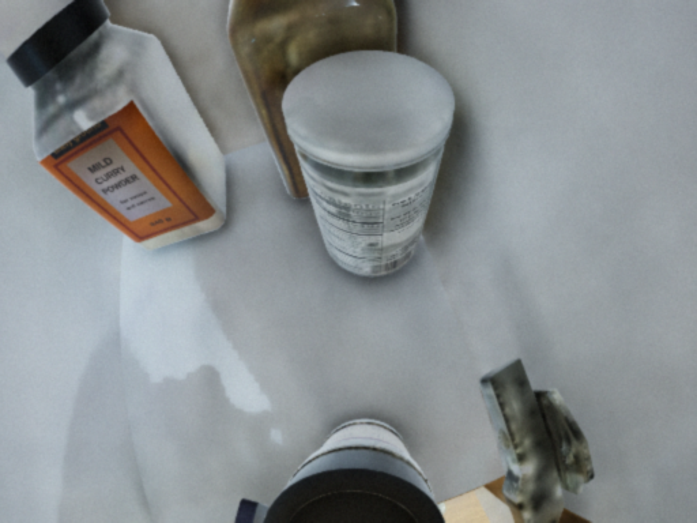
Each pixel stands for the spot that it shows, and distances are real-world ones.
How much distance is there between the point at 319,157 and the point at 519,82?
62 mm

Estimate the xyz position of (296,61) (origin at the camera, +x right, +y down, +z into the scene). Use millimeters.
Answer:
(-22, -85, 112)

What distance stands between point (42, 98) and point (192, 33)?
95 millimetres

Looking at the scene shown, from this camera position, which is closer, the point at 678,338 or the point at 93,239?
the point at 678,338

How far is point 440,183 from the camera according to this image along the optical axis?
0.449 ft

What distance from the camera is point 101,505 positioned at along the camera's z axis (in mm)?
94

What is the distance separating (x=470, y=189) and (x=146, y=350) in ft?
0.691

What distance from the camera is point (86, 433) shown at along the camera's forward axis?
112 millimetres

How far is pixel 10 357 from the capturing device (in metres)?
0.079

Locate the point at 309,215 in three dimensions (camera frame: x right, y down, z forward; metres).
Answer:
(-0.025, -0.030, 0.201)

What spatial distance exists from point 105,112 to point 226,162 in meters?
0.135

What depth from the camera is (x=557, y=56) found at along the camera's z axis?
4.5cm

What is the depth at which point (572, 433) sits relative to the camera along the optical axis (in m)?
0.065

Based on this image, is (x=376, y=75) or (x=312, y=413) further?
(x=312, y=413)

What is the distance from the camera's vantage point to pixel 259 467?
0.142m

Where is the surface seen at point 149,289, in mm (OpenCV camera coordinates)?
(-142, 20, 189)

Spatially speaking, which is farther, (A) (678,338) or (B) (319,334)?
(B) (319,334)

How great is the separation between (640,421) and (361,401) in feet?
0.436

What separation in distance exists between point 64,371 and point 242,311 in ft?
0.391

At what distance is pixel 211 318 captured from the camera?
0.584 ft

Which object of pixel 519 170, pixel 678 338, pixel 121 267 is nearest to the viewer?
pixel 678 338

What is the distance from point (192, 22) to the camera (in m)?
0.126

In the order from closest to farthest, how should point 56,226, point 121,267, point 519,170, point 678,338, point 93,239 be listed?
point 678,338 < point 519,170 < point 56,226 < point 93,239 < point 121,267
